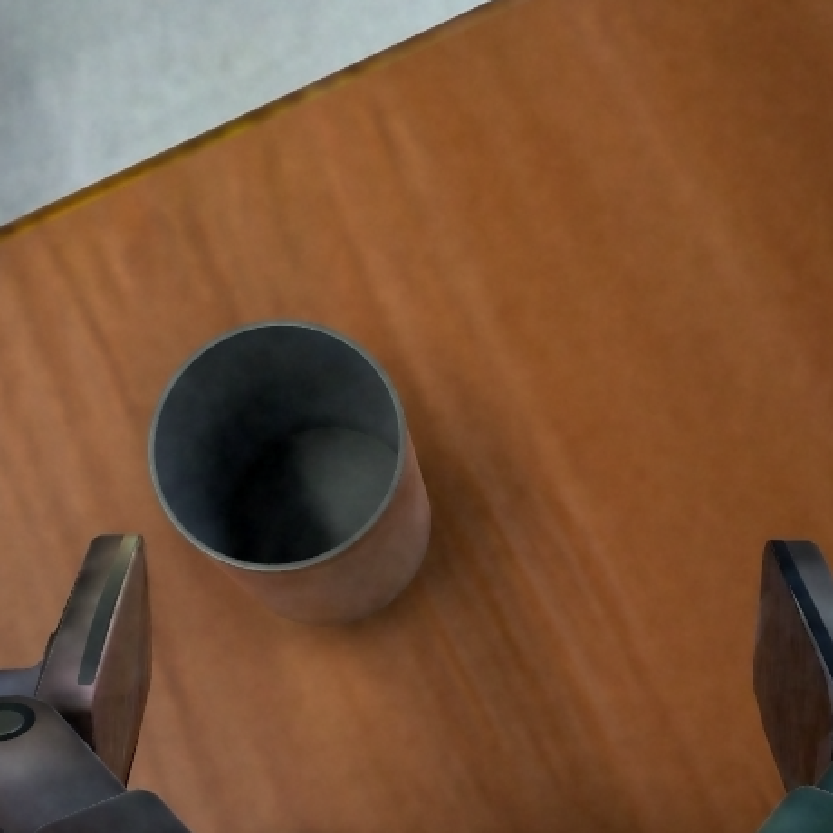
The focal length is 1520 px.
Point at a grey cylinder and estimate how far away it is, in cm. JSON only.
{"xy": [321, 421], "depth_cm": 31.4}
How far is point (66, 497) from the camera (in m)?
0.32
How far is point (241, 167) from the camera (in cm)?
33.6
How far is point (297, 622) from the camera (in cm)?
30.9
